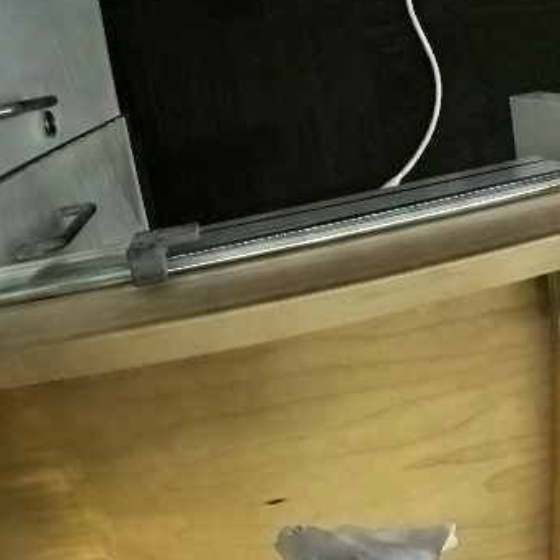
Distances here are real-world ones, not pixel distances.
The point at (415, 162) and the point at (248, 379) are 750 millimetres apart.
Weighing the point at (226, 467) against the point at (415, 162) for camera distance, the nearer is the point at (226, 467).
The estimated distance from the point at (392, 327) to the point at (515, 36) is 813 millimetres.
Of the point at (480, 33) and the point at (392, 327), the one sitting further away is the point at (480, 33).
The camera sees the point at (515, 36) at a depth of 910 millimetres.
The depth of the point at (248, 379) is 287 millimetres.
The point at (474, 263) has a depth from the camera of 189 millimetres.
